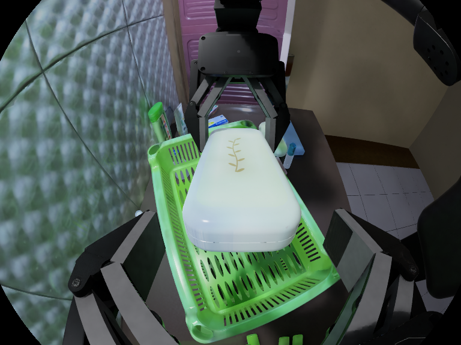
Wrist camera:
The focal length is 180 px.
Taken left-right from the claw, the spot at pixel (x=259, y=35) is located 1.8 cm to the right.
Seen from the gripper's frame, the fingertips reach the spot at pixel (x=204, y=47) by moving 3.4 cm to the left, 12.8 cm up and 8.3 cm forward.
In the end effector frame, the vertical misalignment between the approach axis and the spot at pixel (x=213, y=53) is 12.1 cm up.
The side offset from the fingertips to the spot at pixel (x=213, y=53) works out to 2.6 cm to the left.
In the gripper frame, the vertical correction needed to align with the spot at pixel (x=259, y=35) is 14.2 cm up.
The fingertips would draw even with the spot at pixel (x=213, y=53) after a forward move of 8.3 cm.
